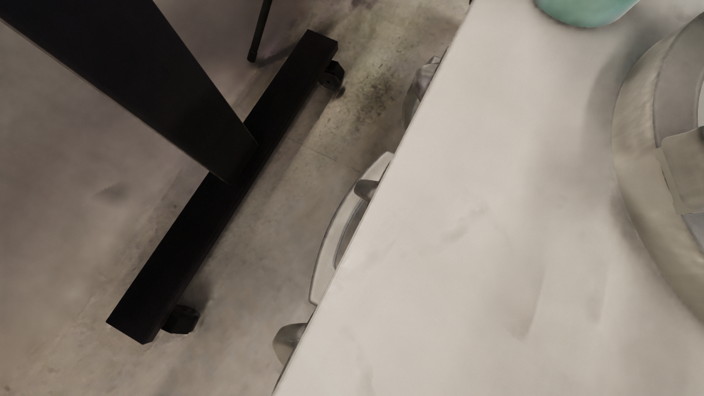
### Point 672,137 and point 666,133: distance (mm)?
14 mm

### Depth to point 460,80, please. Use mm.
95 mm

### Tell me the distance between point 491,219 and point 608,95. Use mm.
63 mm

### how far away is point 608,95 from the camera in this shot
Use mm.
94 mm

